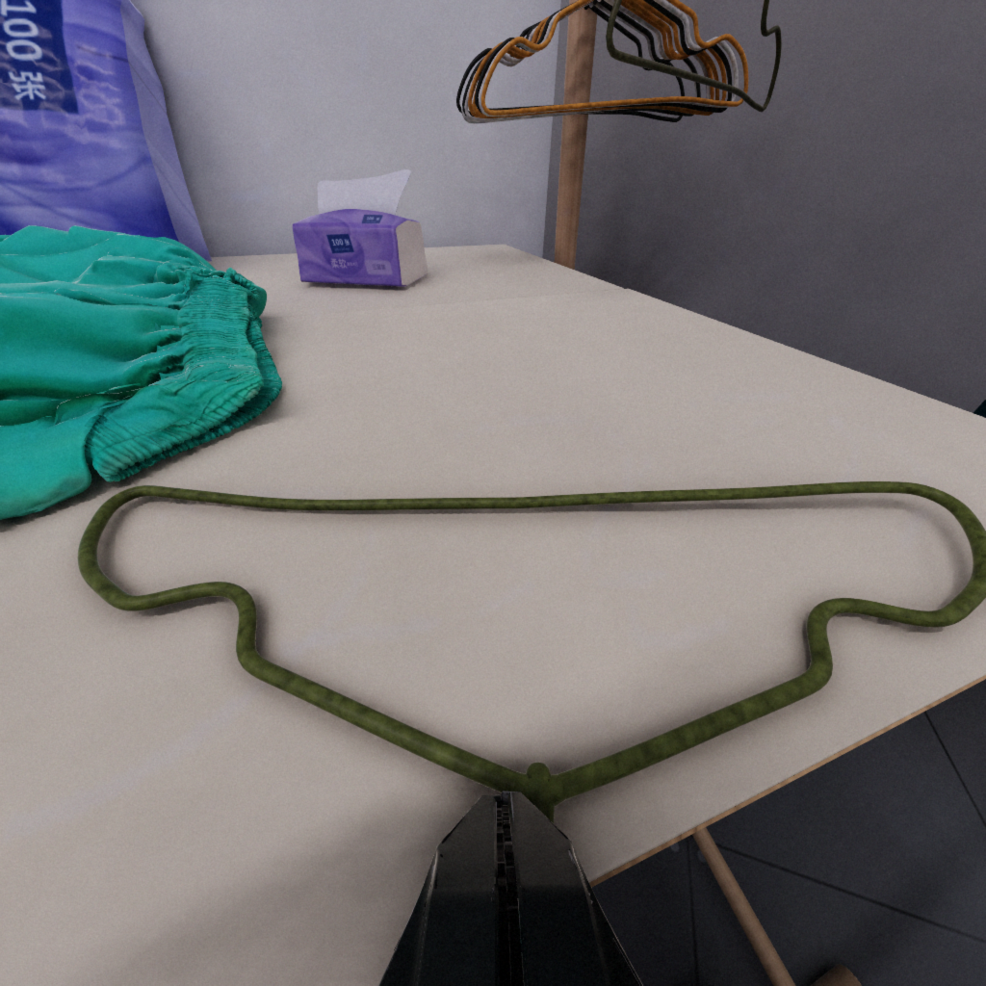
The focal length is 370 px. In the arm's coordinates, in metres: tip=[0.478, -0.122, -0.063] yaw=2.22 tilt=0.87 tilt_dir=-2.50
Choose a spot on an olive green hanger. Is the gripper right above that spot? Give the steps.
Olive green hanger: pixel (591, 775)
Where the gripper would land: (500, 818)
Error right in the picture ≈ 0.018 m
Error up in the picture ≈ 0.005 m
Picture right, in the arm's axes = (cos(yaw), sin(yaw)) = (cos(2.22), sin(2.22)) = (-0.605, 0.797)
Picture up, in the arm's axes = (-sin(yaw), cos(yaw)) = (-0.797, -0.605)
Move = error right · picture right + error up · picture up = 0.018 · (-0.605, 0.797) + 0.005 · (-0.797, -0.605) = (-0.015, 0.011) m
Goal = tip + move = (0.478, -0.122) + (-0.015, 0.011) = (0.463, -0.111) m
Length of the move = √((-0.015)² + 0.011²) = 0.019 m
Lined up (within 0.02 m)? 0.019 < 0.02, so yes
